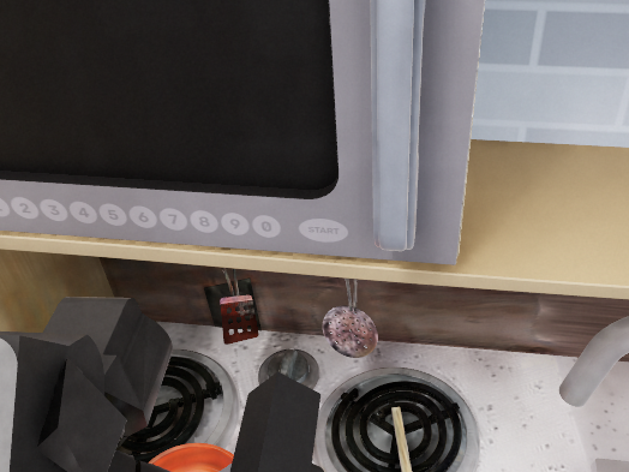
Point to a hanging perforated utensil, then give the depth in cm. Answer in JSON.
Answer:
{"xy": [232, 299], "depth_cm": 51.1}

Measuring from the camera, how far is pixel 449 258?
12.14 inches

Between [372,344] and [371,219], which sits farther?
[372,344]

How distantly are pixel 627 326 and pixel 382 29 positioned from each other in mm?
233

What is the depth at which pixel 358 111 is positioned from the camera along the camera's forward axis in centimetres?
26.6

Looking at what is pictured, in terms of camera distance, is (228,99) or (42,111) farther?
(42,111)

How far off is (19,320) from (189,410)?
5.76 inches

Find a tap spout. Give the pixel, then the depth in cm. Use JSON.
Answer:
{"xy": [582, 384], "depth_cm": 37.2}

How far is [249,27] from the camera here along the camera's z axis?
259mm

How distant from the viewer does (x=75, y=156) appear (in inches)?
12.66

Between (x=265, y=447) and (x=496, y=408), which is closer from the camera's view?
(x=265, y=447)

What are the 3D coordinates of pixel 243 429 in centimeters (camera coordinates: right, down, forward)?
(-3.2, 8.7, 28.8)

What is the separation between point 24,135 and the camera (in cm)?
31.9

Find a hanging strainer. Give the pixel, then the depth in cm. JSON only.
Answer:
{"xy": [375, 335], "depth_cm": 49.5}

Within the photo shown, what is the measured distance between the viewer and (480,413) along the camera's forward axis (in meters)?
0.52

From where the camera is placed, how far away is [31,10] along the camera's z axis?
0.899ft

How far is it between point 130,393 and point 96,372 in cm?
5.0

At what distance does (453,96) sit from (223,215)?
0.424 ft

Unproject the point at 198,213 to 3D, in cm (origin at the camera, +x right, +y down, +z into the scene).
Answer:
(-5.7, -1.1, 32.1)

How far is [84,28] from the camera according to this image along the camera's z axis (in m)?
0.28
